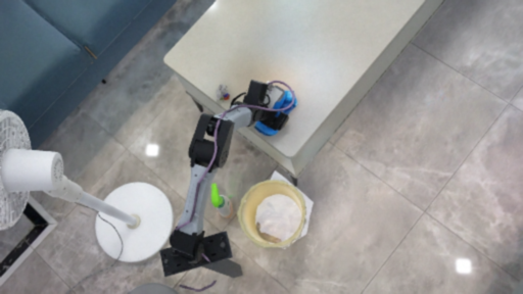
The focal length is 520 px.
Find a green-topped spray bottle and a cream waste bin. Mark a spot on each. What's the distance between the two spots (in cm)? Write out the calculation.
Green-topped spray bottle: pixel (225, 209), depth ≈ 213.0 cm
Cream waste bin: pixel (248, 200), depth ≈ 199.3 cm
Gap in the image plane ≈ 11.2 cm
Depth gap = 213.0 - 199.3 = 13.7 cm
Straight-line distance = sqrt(gap in the image plane^2 + depth gap^2) = sqrt(11.2^2 + 13.7^2) = 17.7 cm
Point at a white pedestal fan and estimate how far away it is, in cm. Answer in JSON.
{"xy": [152, 215], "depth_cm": 225.8}
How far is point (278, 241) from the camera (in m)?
2.047
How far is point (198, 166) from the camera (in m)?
1.379
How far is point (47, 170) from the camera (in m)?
1.367
